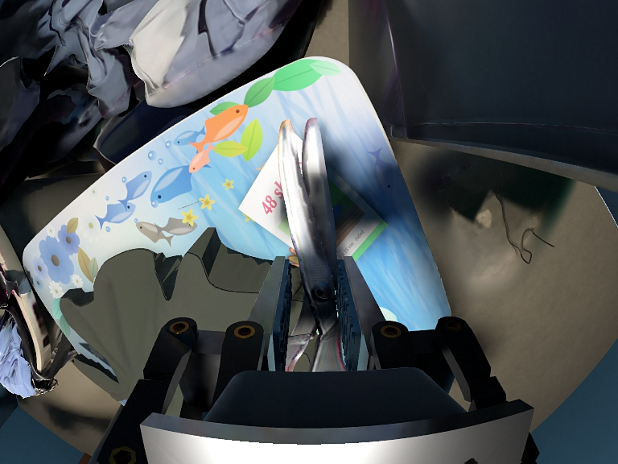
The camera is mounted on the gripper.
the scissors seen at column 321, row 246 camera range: 5.6 in
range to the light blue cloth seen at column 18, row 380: 15.3 in
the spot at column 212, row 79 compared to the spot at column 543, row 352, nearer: The spot at column 212, row 79
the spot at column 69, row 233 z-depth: 13.6 in
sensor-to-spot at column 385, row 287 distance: 14.5 in
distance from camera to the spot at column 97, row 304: 13.7 in
